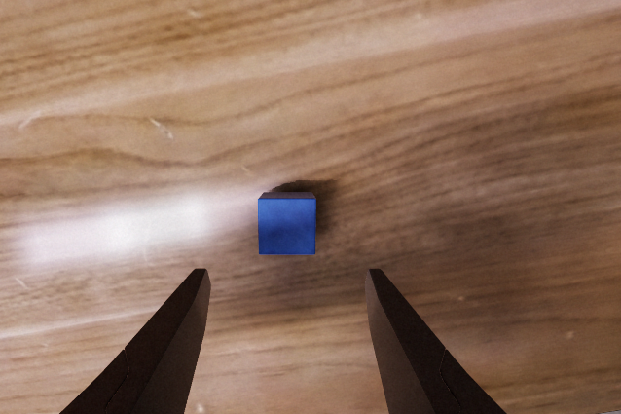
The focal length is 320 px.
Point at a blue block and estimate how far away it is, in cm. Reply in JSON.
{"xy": [283, 236], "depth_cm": 14.0}
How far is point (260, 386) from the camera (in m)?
0.18
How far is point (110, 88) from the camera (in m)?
0.15
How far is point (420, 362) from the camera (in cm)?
7.8
